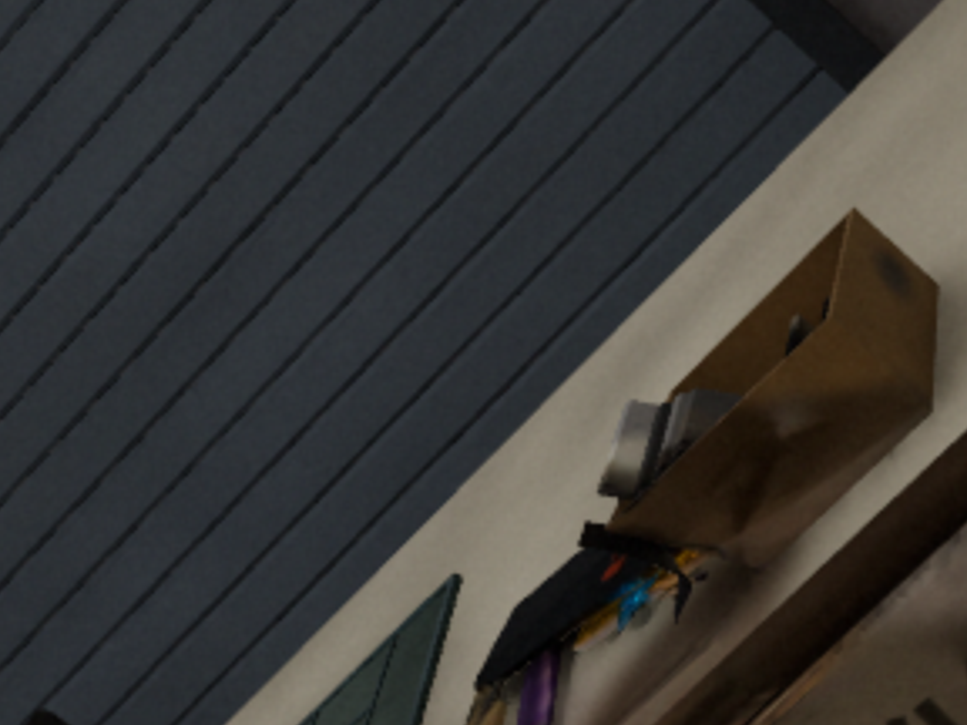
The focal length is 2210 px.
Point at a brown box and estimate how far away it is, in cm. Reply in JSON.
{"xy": [794, 468], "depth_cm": 84.1}
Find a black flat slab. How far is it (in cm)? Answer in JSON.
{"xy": [538, 619], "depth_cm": 99.7}
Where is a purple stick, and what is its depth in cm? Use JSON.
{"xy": [532, 699], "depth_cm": 93.8}
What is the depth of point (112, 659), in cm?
301.5
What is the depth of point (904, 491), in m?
0.80
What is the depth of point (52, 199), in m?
2.81
